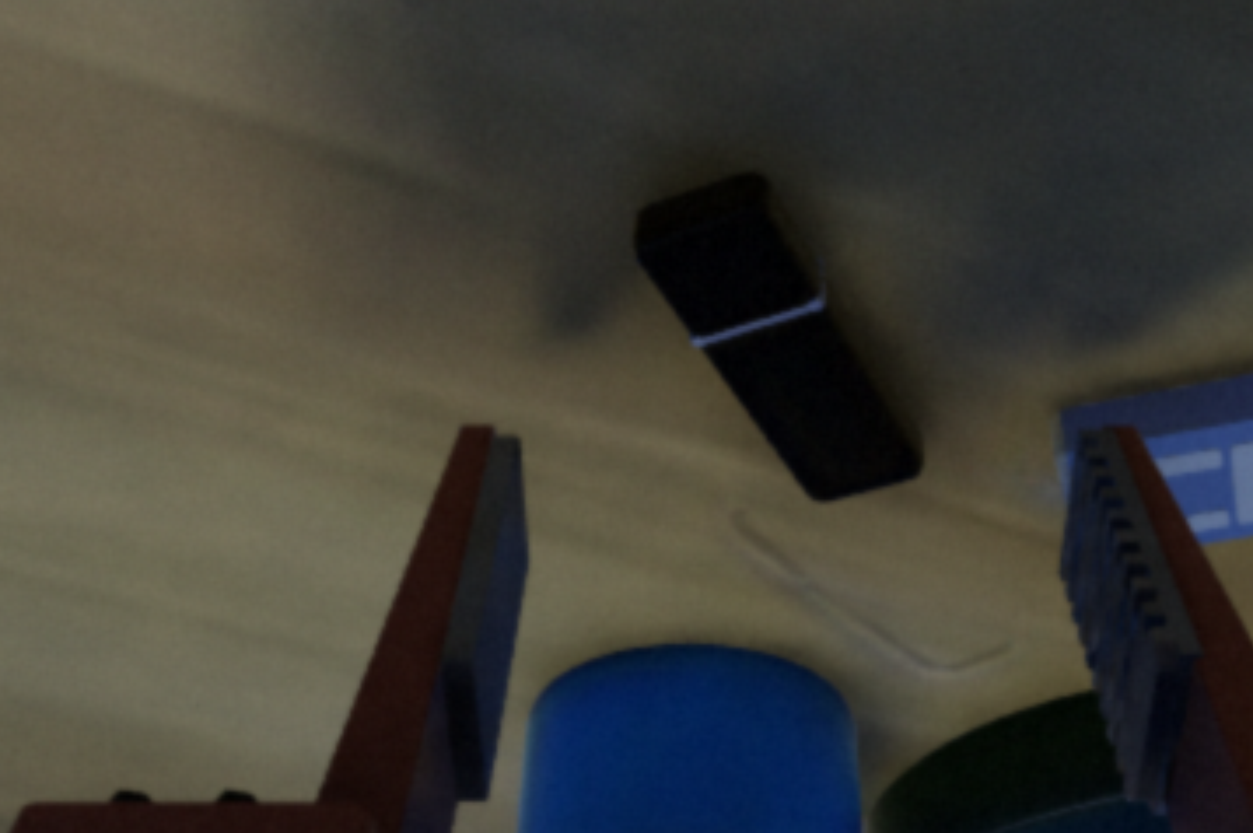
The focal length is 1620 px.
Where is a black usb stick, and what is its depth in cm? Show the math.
Location: (747, 236)
Edges: (724, 378), (842, 301)
Apparent size = sqrt((842 - 724)**2 + (378 - 301)**2) = 141 px
Physical size ~ 1.8 cm
Distance from the camera = focal length * physical size / apparent size = 1620 * 1.8 / 141 = 20.7 cm
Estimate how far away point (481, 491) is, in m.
0.173
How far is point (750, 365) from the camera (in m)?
0.208
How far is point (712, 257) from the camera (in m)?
0.193
